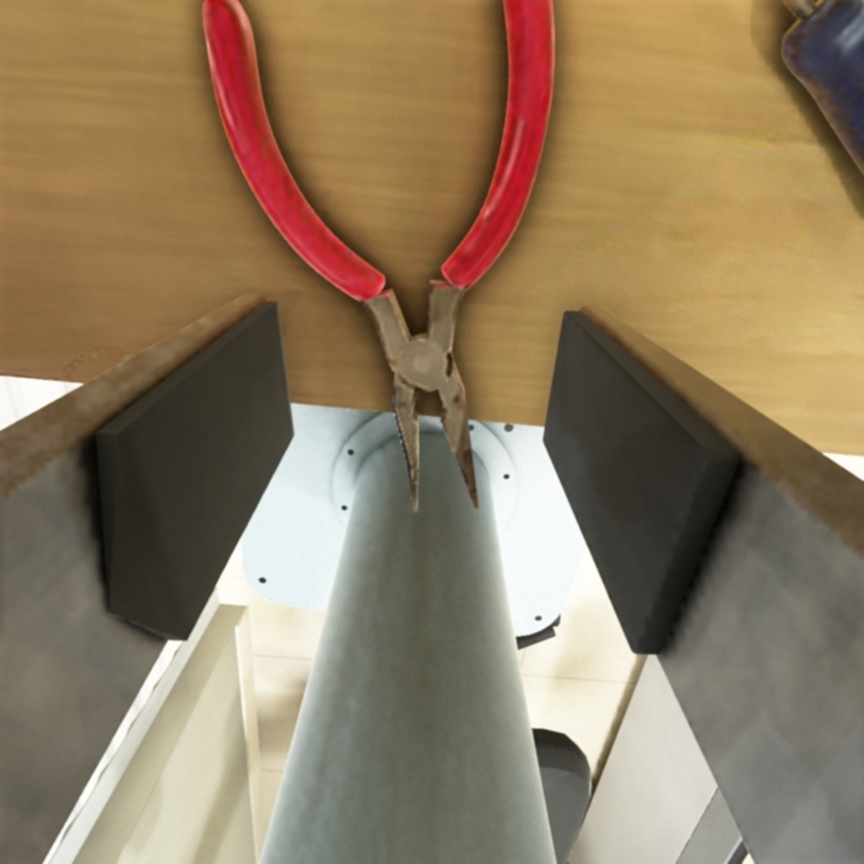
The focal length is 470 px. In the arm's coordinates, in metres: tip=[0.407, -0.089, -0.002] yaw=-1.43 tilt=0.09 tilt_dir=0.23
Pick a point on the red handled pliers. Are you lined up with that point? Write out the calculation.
Red handled pliers: at (529, 117)
Spot straight below the gripper: (424, 348)
Error right in the image ≈ 0.020 m
Error up in the image ≈ 0.048 m
Image right, in the arm's axes = (cos(yaw), sin(yaw)) = (cos(-1.43), sin(-1.43)) = (0.140, -0.990)
Image up, in the arm's axes = (-sin(yaw), cos(yaw)) = (0.990, 0.140)
Move = error right × image right + error up × image up = 0.020 × (0.140, -0.990) + 0.048 × (0.990, 0.140) = (0.050, -0.013) m
New position = tip + move = (0.407, -0.089) + (0.050, -0.013) = (0.457, -0.102) m
Length of the move = √(0.050² + (-0.013)²) = 0.052 m
Lined up (within 0.02 m)? 0.052 ≥ 0.02, so no
